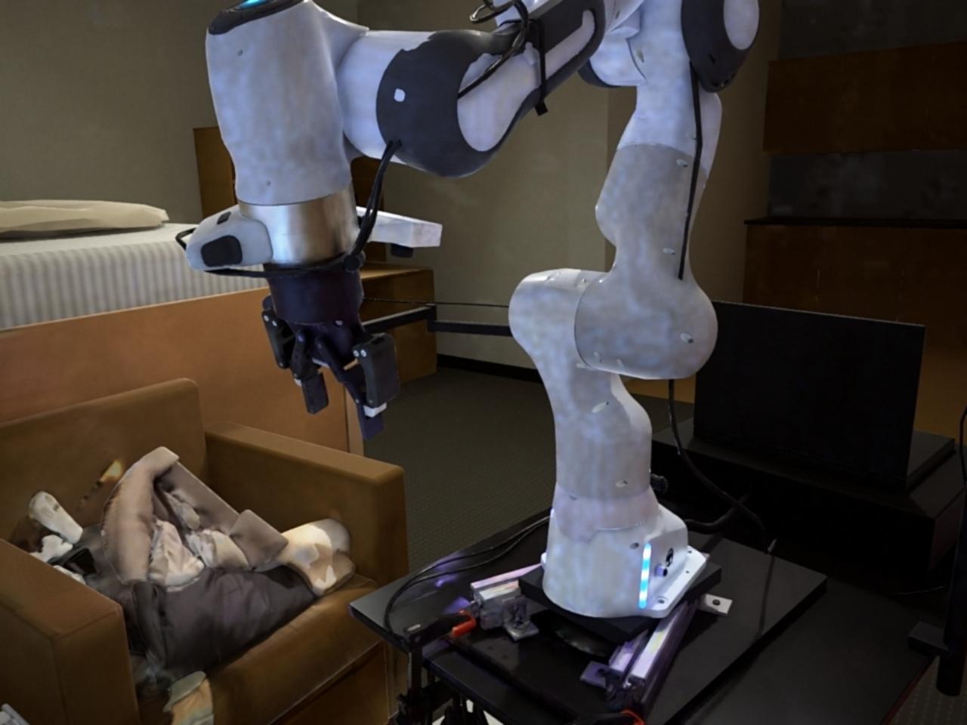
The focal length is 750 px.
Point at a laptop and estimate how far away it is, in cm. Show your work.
Pixel: (815, 390)
Endpoints: (695, 382), (916, 408)
Apparent size = √((916 − 695)² + (408 − 382)²) = 223 px
Actual size ≈ 35.5 cm
Distance from the camera = focal length × actual size / apparent size = 750 × 35.5 / 223 = 119.4 cm
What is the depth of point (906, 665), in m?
0.875
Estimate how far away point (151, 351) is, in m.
1.871
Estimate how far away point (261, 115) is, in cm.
50.6
